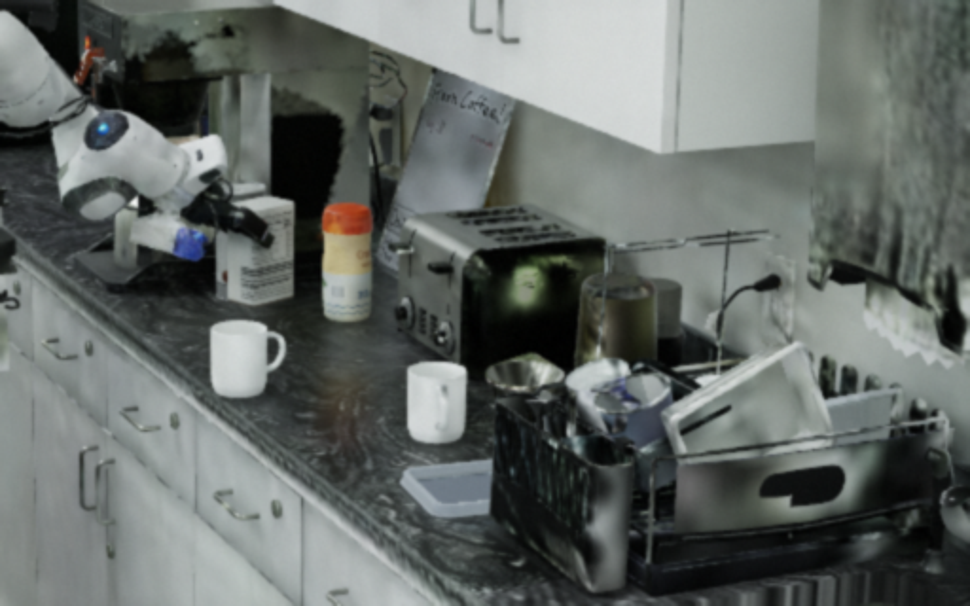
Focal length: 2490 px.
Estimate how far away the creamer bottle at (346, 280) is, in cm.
389.2
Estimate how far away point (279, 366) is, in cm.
357.2
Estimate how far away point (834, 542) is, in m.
2.832
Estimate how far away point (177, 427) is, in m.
3.620
